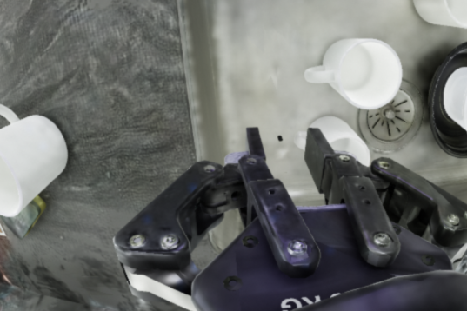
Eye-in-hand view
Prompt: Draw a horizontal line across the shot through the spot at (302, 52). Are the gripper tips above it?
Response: No.

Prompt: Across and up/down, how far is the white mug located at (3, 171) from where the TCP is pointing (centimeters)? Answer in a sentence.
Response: The offset is 27.8 cm to the left and 6.1 cm down.

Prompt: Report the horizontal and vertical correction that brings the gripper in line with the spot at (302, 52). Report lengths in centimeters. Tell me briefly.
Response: Slide 6.7 cm to the right and 2.0 cm up.

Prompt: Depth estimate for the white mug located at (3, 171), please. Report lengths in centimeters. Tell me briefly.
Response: That's 24.4 cm.

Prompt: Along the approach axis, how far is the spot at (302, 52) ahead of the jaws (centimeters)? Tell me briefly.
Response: I'd say 23.1 cm.

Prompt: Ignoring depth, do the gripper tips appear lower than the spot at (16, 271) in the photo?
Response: No.

